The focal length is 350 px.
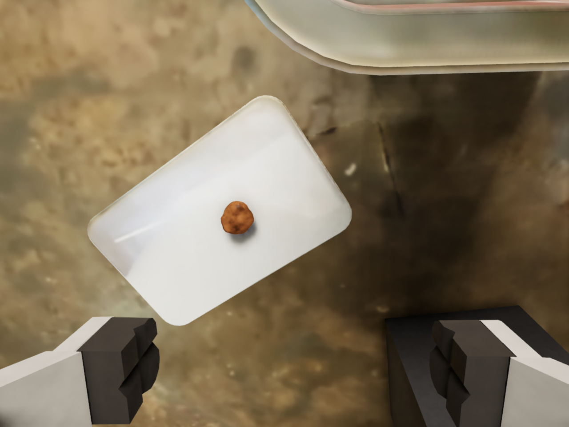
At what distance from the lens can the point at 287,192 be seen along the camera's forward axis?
27.3 centimetres

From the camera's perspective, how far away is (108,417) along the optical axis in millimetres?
75

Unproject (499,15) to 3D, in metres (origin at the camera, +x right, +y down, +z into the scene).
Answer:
(0.042, -0.039, 0.069)

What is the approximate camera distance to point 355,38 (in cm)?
6.9

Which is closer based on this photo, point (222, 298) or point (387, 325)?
point (222, 298)

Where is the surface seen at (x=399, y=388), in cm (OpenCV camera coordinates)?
(11.4, 17.2, 34.4)

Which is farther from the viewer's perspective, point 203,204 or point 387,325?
point 387,325

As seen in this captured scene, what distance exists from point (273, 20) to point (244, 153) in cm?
19.7

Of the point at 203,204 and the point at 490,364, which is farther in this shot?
the point at 203,204

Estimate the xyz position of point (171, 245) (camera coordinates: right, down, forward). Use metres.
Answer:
(-0.094, 0.027, 0.291)

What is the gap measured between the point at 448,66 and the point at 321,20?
0.03 meters

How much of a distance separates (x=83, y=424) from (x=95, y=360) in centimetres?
1.5

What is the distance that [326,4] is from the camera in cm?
6.8

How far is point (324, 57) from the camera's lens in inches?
2.78

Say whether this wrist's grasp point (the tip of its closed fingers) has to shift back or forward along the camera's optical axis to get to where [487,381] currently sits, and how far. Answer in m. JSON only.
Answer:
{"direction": "back", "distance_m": 0.021}

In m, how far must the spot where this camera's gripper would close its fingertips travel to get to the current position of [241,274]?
0.21

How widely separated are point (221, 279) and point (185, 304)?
0.04 metres

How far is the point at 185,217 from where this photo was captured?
282 millimetres

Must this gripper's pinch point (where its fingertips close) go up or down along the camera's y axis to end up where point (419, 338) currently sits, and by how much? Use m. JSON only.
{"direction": "down", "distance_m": 0.090}

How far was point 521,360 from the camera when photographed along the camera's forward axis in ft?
0.22

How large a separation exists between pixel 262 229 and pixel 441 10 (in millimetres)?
227

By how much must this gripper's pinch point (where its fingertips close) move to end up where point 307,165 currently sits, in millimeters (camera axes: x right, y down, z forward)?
(15, -69, 174)

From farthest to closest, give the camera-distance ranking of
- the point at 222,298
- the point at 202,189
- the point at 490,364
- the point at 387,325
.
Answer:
the point at 387,325
the point at 222,298
the point at 202,189
the point at 490,364

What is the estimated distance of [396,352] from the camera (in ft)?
1.10

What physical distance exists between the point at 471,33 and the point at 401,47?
1.4 centimetres

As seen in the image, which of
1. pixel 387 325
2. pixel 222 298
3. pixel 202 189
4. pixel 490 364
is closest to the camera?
pixel 490 364

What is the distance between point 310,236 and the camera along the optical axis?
284 mm
